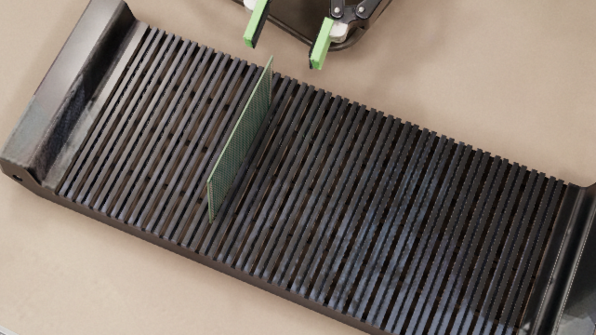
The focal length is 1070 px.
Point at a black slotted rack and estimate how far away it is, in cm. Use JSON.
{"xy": [569, 325], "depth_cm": 80.0}
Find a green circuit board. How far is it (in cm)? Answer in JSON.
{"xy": [219, 189], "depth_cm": 84.5}
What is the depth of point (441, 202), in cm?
86.9
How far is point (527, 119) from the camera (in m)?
0.932
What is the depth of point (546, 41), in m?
0.966
